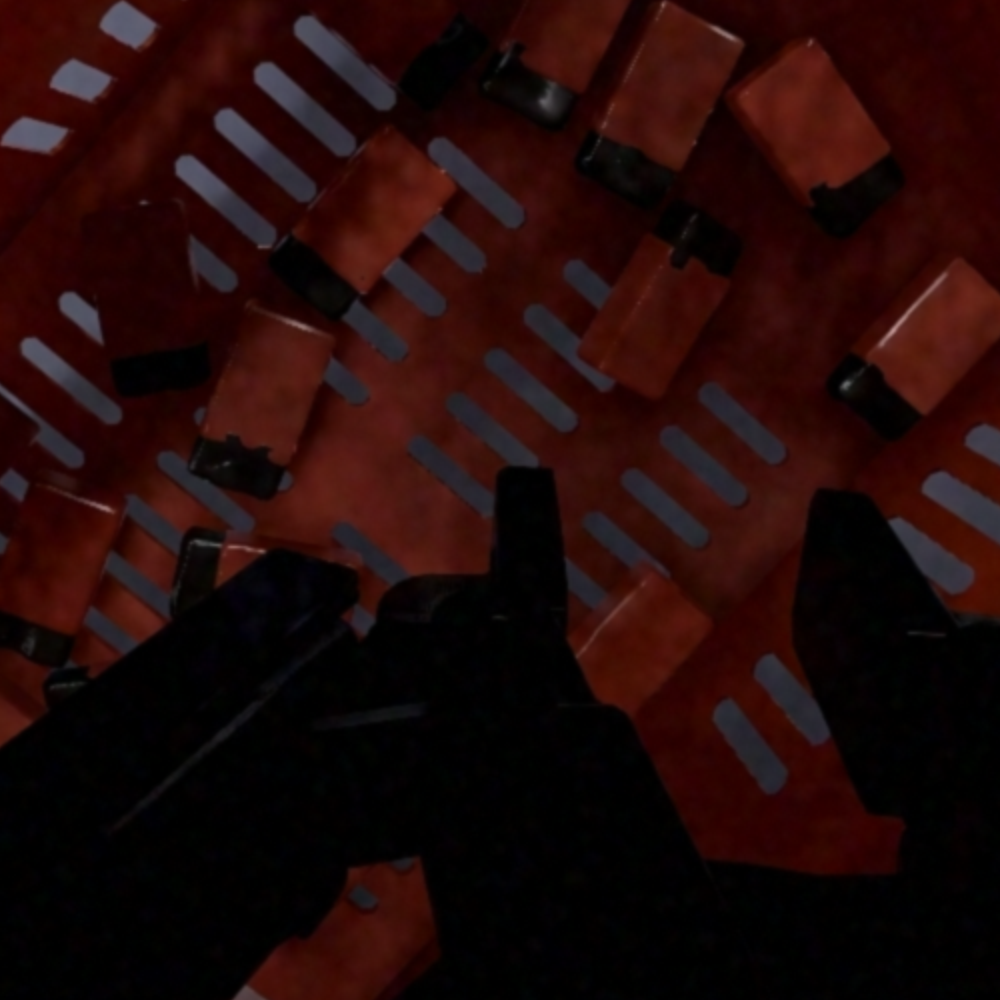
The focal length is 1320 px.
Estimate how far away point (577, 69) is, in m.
0.295
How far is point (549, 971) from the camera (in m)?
0.078
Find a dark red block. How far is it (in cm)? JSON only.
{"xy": [417, 29], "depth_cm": 29.2}
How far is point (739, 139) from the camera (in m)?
0.313
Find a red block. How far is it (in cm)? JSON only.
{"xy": [577, 31], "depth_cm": 29.4}
